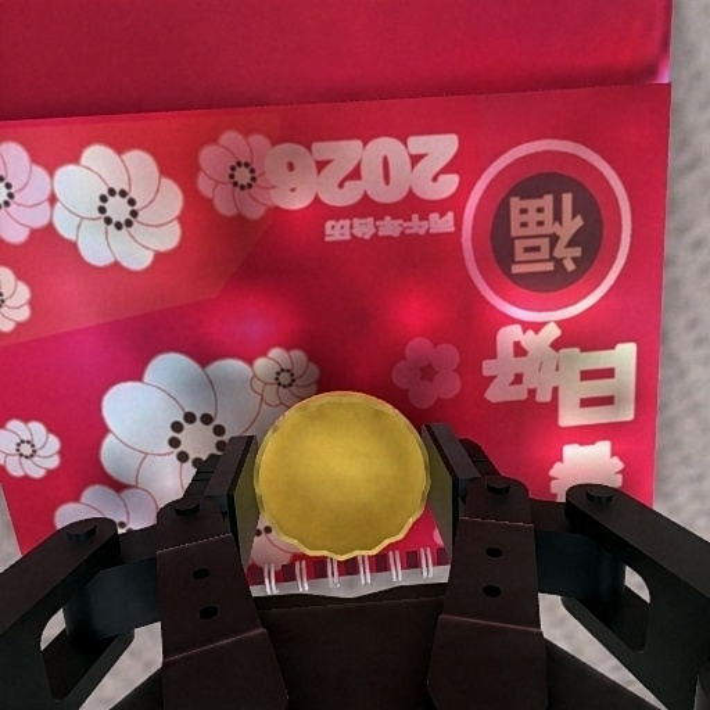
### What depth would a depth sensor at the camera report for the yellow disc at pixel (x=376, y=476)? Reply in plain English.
The camera is separated from the yellow disc at pixel (x=376, y=476) by 0.160 meters.

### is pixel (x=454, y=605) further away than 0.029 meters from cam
Yes.

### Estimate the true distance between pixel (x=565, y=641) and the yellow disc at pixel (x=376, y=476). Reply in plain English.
A straight line from pixel (x=565, y=641) to the yellow disc at pixel (x=376, y=476) would be 0.118 meters long.

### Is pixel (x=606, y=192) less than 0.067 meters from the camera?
No.

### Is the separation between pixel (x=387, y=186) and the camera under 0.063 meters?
No.

